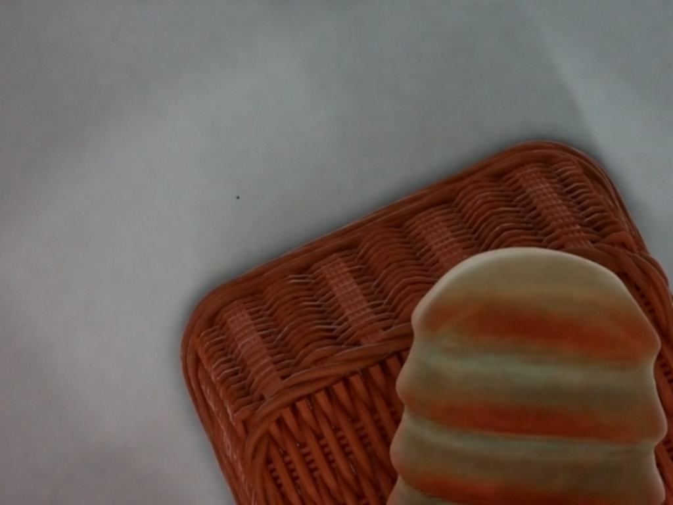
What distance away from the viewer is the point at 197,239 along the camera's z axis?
1.088ft

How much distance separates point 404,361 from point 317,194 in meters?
0.112

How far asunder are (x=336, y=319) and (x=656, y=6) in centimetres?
19.2

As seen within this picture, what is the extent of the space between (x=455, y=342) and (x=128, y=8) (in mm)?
224

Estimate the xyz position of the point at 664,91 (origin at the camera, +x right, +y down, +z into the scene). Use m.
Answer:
(0.136, -0.067, 0.330)

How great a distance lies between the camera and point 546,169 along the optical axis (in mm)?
304

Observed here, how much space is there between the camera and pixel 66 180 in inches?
13.00

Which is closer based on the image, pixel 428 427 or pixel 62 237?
pixel 428 427

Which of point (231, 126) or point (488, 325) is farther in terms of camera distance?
point (231, 126)

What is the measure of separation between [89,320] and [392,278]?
0.459 ft

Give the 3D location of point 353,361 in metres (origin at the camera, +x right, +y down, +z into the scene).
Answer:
(0.005, 0.032, 0.235)

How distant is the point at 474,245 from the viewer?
271mm

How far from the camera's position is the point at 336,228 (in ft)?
1.088

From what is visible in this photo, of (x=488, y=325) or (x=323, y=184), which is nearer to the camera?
(x=488, y=325)

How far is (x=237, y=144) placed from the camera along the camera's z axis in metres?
0.330

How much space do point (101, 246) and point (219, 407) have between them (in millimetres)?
96

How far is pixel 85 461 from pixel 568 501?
23.0 centimetres

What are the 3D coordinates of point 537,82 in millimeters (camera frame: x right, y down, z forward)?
(83, -70, 330)

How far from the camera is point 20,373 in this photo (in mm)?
334

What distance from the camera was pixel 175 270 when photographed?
13.07 inches

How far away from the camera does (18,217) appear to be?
1.085 ft
